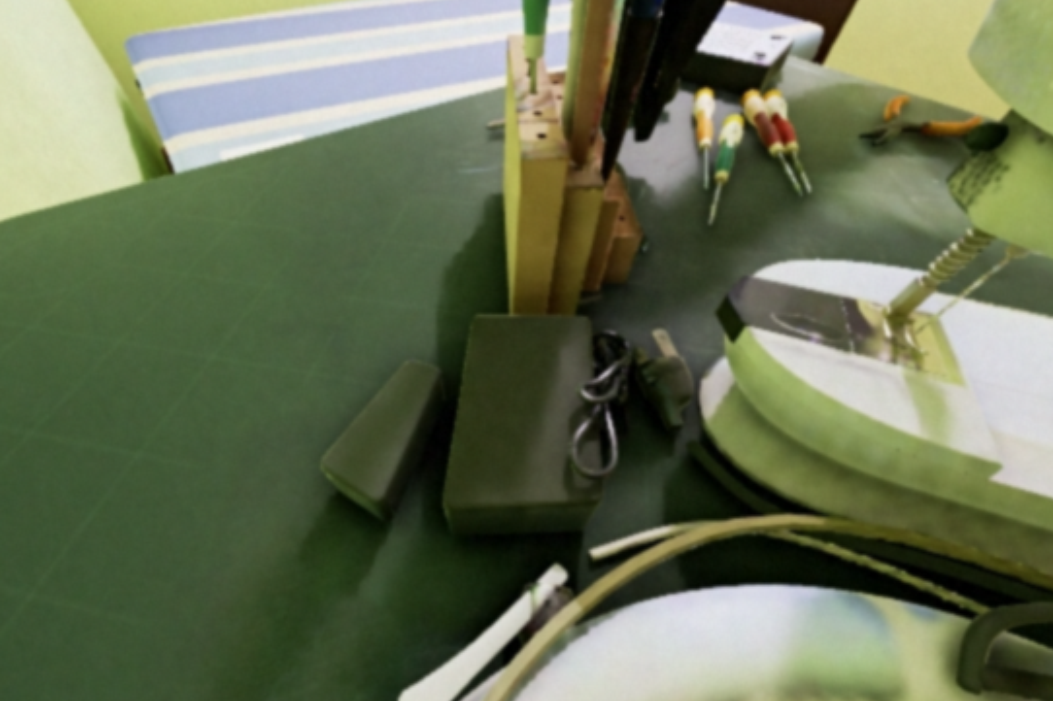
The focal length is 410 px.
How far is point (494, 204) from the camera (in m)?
0.270
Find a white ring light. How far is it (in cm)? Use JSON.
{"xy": [809, 661], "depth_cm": 9.8}
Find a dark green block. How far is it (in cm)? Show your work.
Position in the image: (408, 402)
Endpoints: (352, 498), (421, 361)
Span in the image = sqrt((421 - 352)^2 + (498 - 361)^2) = 153 px
True span: about 5.5 cm
Distance = focal length * true span / span in the image = 410 * 5.5 / 153 = 14.7 cm
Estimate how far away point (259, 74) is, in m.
1.064
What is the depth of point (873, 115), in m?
0.355
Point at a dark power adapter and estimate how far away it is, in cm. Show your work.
Position in the image: (537, 369)
Endpoints: (523, 314), (523, 534)
Span in the image = 534 - 314 = 220 px
True span: about 8.1 cm
Distance = focal length * true span / span in the image = 410 * 8.1 / 220 = 15.1 cm
